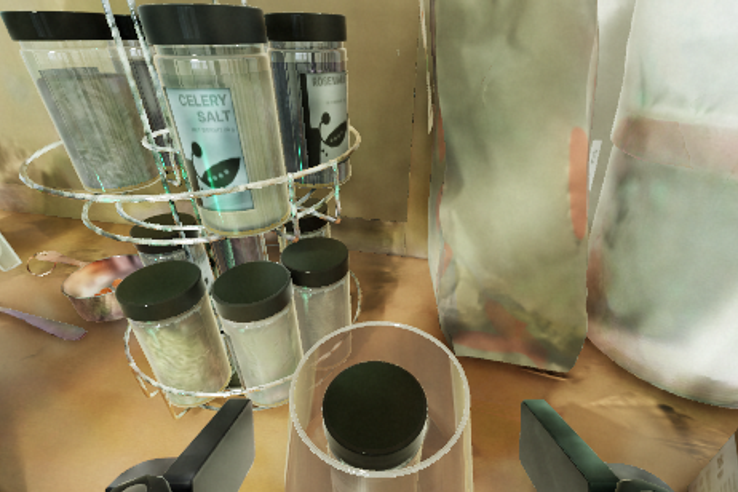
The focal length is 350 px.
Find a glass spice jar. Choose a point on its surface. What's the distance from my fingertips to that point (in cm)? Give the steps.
Where the fingertips would meet: at (385, 407), depth ≈ 12.6 cm
Glass spice jar: at (240, 147), depth ≈ 14.5 cm
Ahead = object depth - fingertip depth = 14.5 - 12.6 = 1.9 cm
Right of the fingertips ≈ -6.0 cm
Down from the fingertips ≈ -9.9 cm
Total distance = √(ahead² + right² + down²) = √(1.9² + (-6.0)² + (-9.9)²) = 11.7 cm
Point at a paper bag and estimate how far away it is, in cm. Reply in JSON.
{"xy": [488, 59], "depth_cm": 19.2}
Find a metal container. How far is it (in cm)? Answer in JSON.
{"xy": [87, 277], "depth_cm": 34.8}
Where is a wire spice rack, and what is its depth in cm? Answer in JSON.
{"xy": [31, 158], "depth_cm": 18.0}
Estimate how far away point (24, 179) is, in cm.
15.3
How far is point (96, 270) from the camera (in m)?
0.355
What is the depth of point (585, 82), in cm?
18.1
